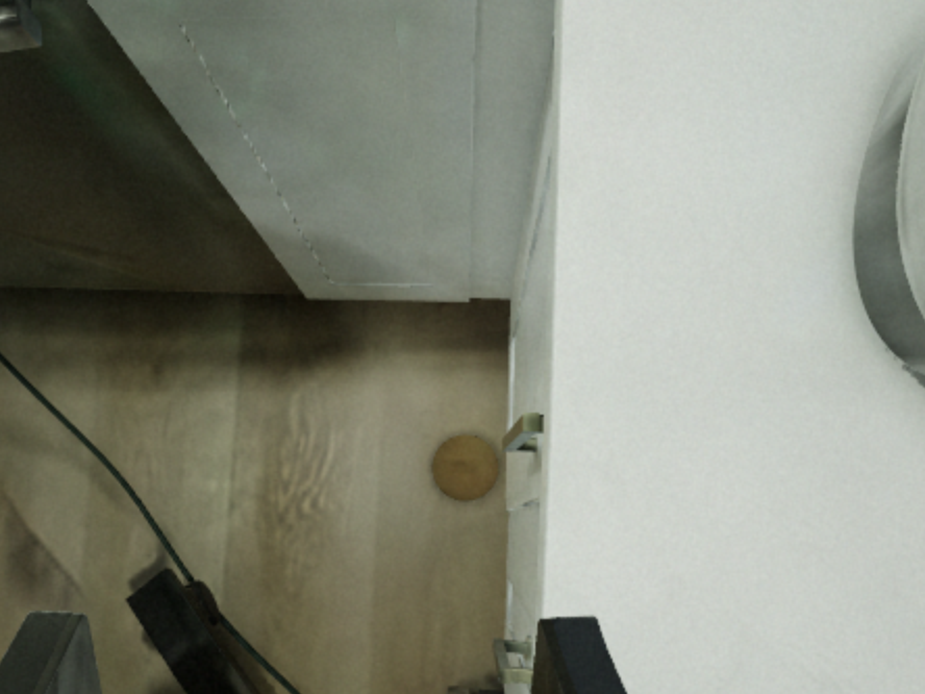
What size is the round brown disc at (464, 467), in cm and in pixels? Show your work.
True size ≈ 9.7 cm
Opposite edges: (431, 467), (497, 467)
Size in pixels = 497 - 431 = 66 px
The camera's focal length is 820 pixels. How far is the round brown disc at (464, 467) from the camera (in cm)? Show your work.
Distance = focal length · true size / size in pixels = 820 · 9.7 / 66 = 120.5 cm
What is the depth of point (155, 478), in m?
1.279
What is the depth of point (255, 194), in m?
0.772
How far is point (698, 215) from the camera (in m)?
0.312
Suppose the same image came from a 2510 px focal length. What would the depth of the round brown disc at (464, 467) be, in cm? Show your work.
Distance = focal length · true size / size in pixels = 2510 · 9.7 / 66 = 368.9 cm
